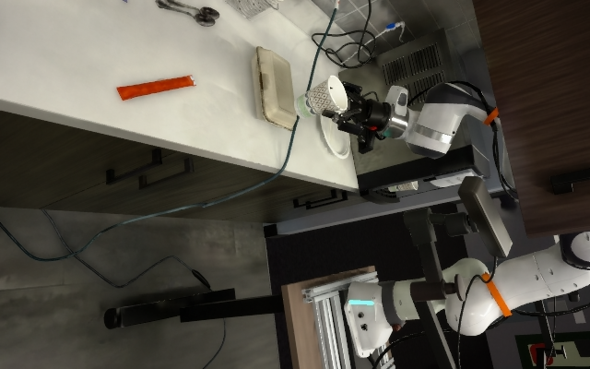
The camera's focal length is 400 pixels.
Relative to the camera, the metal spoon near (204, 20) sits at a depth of 104 centimetres.
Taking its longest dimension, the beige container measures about 22 centimetres.
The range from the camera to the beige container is 111 centimetres.
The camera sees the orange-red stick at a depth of 78 centimetres.
